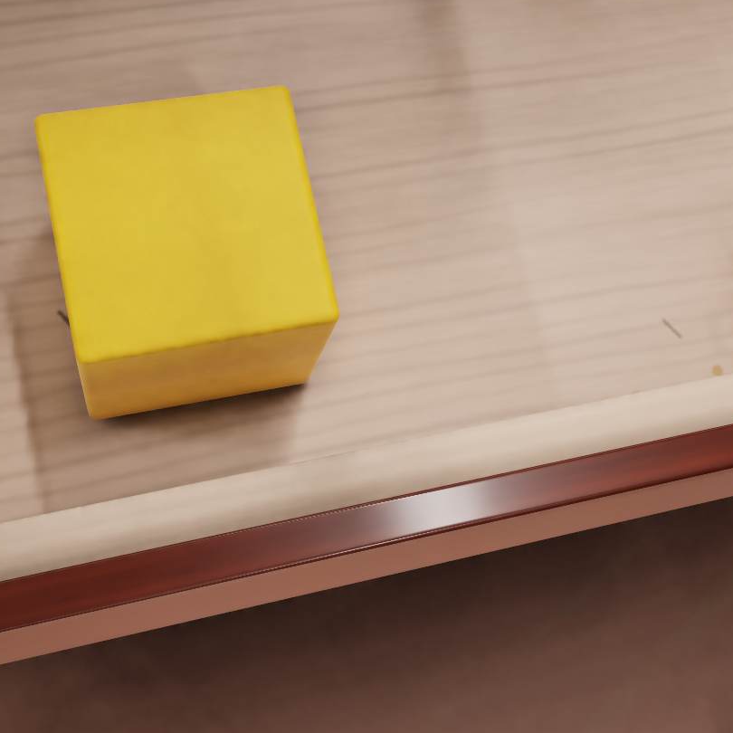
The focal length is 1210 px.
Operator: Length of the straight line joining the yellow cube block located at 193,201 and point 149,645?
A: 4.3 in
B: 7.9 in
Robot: A: 4.3 in
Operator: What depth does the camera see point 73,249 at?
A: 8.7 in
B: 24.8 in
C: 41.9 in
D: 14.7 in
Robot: A: 8.7 in
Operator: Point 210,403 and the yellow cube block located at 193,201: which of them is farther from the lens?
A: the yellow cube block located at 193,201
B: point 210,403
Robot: B: point 210,403
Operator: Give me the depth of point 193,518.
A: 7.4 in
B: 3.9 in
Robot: A: 7.4 in
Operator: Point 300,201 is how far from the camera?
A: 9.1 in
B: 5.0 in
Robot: A: 9.1 in
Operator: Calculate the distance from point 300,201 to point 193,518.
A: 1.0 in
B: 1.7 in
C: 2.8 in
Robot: C: 2.8 in
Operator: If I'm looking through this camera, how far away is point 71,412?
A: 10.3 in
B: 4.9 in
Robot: A: 10.3 in
